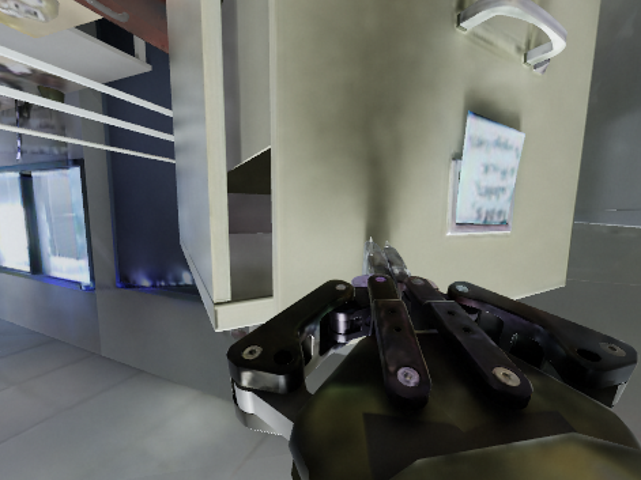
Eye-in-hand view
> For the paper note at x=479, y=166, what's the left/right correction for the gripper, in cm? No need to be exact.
8 centimetres to the right
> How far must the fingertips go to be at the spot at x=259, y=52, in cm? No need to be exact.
17 centimetres
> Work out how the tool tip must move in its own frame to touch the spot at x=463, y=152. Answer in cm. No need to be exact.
7 centimetres to the right, 6 centimetres up, 5 centimetres forward
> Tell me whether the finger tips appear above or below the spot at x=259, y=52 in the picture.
Below
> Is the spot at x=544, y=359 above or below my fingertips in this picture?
Below
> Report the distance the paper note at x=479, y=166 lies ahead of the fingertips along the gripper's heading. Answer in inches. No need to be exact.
2 inches
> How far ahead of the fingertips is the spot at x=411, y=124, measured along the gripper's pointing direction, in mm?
39 millimetres
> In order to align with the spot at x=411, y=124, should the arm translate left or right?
Right
